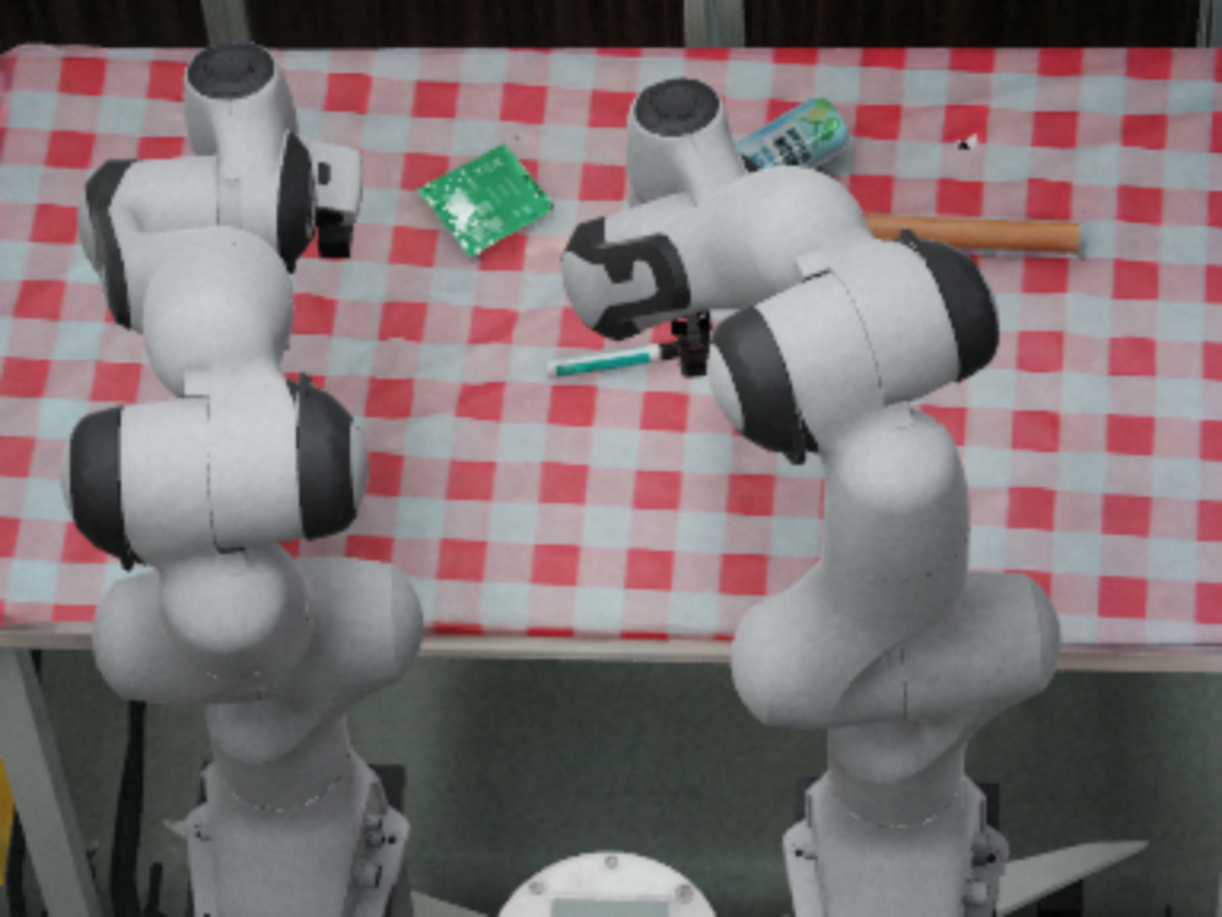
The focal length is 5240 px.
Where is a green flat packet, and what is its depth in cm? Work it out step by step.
Pixel: (491, 214)
Edge pixels: (444, 222), (527, 175)
Apparent size = √((527 − 444)² + (222 − 175)²) = 95 px
Physical size ≈ 9.0 cm
Distance from the camera = focal length × physical size ÷ apparent size = 5240 × 9.0 ÷ 95 = 496.4 cm
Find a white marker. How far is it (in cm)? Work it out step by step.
Pixel: (603, 361)
Edge pixels: (547, 369), (658, 352)
Apparent size = √((658 − 547)² + (369 − 352)²) = 112 px
Physical size ≈ 9.9 cm
Distance from the camera = focal length × physical size ÷ apparent size = 5240 × 9.9 ÷ 112 = 463.2 cm
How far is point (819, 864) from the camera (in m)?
4.31
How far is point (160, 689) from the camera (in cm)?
405.5
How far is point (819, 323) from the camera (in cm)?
380.8
